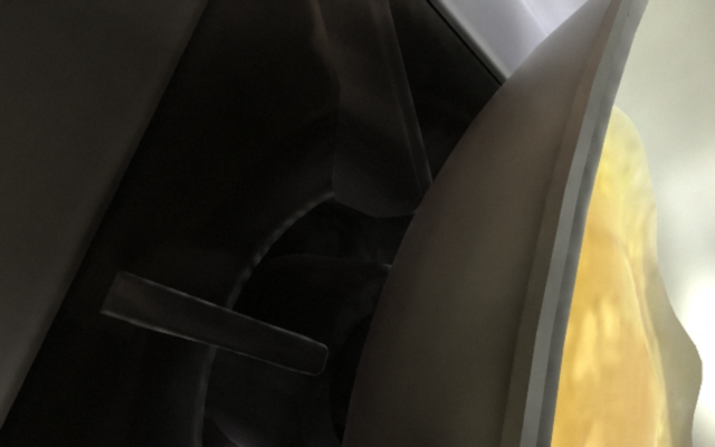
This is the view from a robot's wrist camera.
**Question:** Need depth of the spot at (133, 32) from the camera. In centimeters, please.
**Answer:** 12.4

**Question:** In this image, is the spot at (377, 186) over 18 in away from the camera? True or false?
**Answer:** false

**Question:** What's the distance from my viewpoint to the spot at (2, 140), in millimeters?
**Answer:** 106

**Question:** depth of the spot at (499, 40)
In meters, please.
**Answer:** 0.238

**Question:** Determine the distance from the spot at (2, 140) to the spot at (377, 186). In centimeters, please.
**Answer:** 11.3

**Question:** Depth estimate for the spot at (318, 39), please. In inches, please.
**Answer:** 6.6

